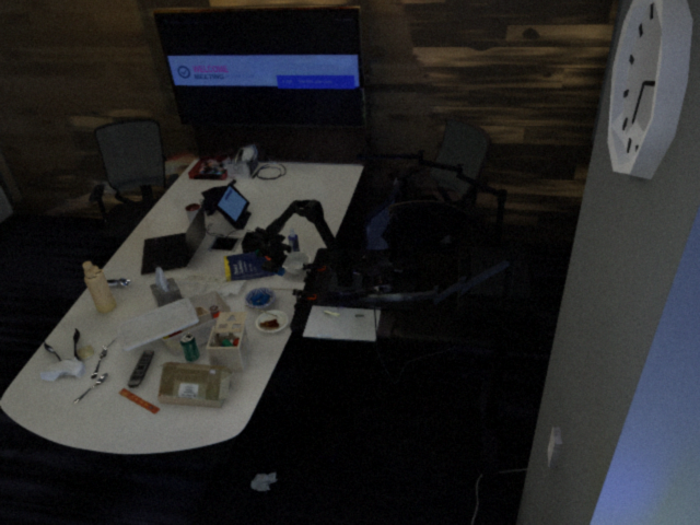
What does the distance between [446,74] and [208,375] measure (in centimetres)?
249.4

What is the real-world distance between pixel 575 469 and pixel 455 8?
2.924 meters

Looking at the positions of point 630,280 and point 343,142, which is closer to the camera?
point 630,280

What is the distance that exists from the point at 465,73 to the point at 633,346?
9.992ft

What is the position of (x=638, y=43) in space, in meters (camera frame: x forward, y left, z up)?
(1.075, -0.526, 0.400)

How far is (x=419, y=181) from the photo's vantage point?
4.265 m

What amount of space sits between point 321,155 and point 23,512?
8.571ft

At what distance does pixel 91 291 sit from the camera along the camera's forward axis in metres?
2.765

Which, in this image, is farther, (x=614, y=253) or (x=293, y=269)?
(x=293, y=269)

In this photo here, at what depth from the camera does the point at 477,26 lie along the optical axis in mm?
3574

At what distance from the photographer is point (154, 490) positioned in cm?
289.3

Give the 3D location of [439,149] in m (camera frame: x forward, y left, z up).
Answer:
(4.090, -0.618, 0.785)

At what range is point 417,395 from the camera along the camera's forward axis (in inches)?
129.28

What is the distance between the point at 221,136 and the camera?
4.015 metres

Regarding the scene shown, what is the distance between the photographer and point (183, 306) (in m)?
2.648

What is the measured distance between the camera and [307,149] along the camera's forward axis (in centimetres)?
394.6

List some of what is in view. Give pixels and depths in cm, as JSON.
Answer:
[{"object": "brown cardboard box", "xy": [181, 376], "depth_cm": 234.0}, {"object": "wooden shape sorter box", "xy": [232, 356], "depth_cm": 241.8}, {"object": "tv remote", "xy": [137, 380], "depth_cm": 243.9}, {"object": "white rectangular panel", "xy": [339, 324], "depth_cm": 244.9}, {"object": "white bin lid", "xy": [136, 331], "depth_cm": 254.4}, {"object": "chair", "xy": [142, 147], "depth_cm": 418.8}]

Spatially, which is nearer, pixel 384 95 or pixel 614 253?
pixel 614 253
